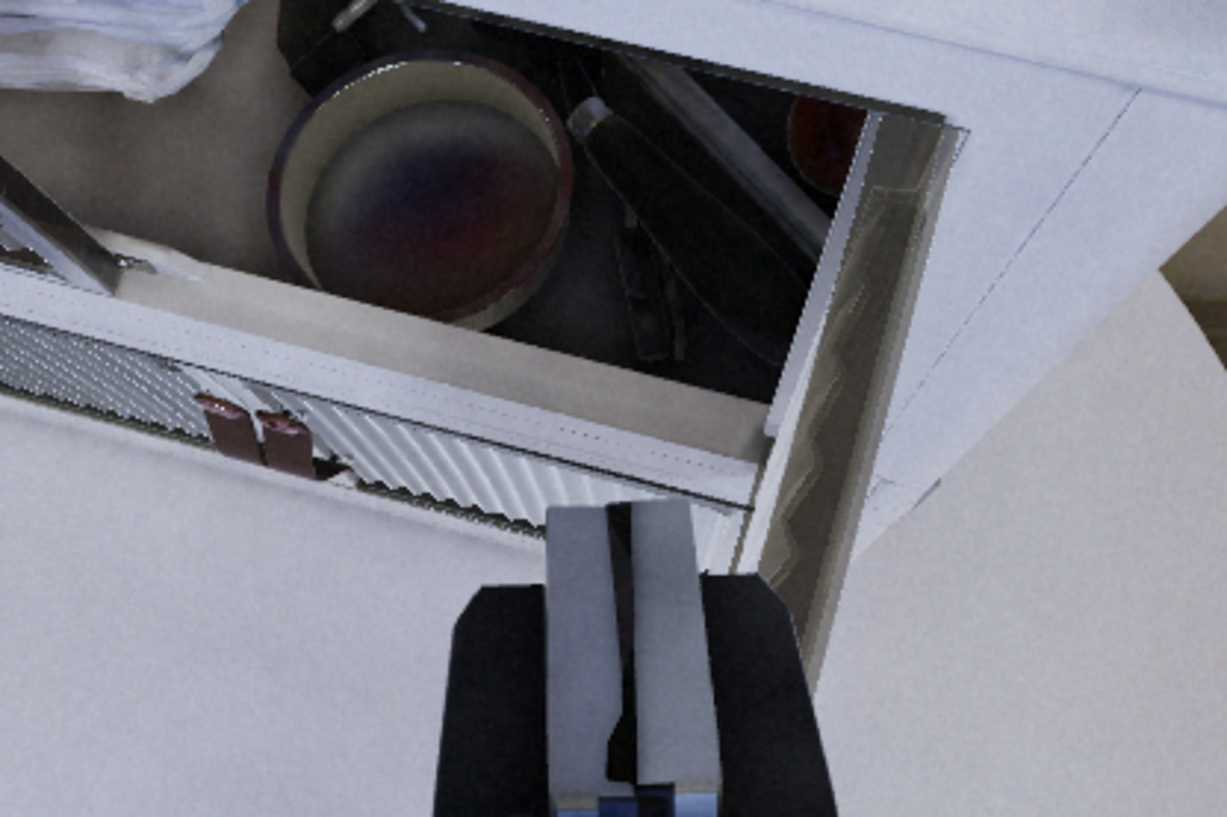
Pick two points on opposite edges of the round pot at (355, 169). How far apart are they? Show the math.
Real size ~ 9.3 cm
Edges: (280, 143), (569, 216)
Size in the image = sqrt((569 - 280)**2 + (216 - 143)**2) = 298 px
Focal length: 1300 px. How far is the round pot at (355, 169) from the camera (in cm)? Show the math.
Distance from the camera = focal length * real size / size in the image = 1300 * 9.3 / 298 = 40.6 cm
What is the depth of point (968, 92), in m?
0.146
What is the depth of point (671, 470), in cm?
38.8
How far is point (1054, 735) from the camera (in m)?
0.636
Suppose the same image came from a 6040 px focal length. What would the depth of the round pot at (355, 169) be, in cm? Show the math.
Distance from the camera = focal length * real size / size in the image = 6040 * 9.3 / 298 = 188.5 cm
